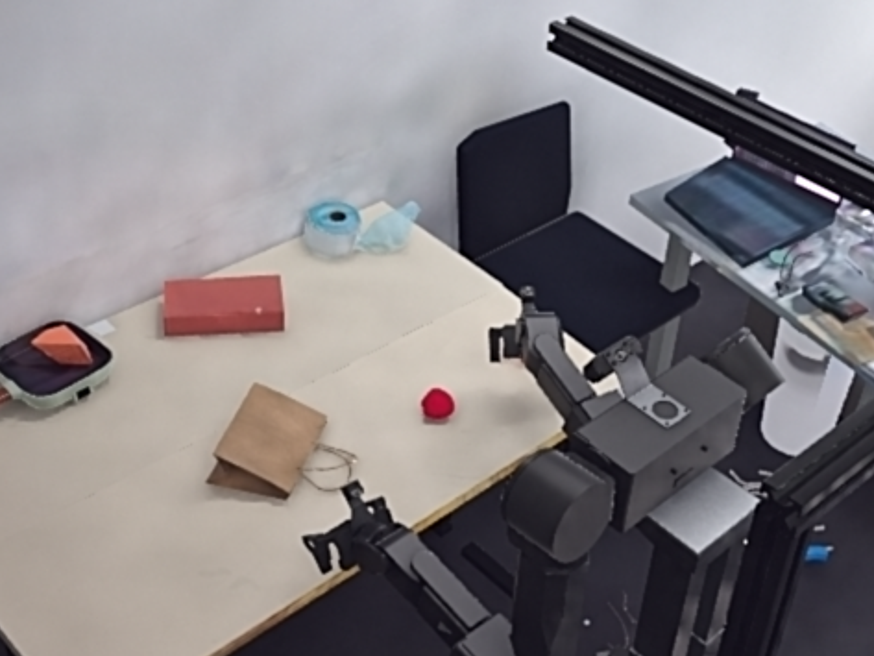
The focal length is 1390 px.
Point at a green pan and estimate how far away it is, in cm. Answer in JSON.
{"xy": [47, 374], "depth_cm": 258.2}
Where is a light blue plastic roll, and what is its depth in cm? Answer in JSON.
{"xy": [340, 241], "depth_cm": 299.0}
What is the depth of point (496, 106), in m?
3.364
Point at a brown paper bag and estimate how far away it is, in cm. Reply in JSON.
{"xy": [287, 437], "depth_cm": 250.4}
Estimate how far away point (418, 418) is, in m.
2.636
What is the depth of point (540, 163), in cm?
355.9
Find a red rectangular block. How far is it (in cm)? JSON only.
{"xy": [242, 294], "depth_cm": 279.5}
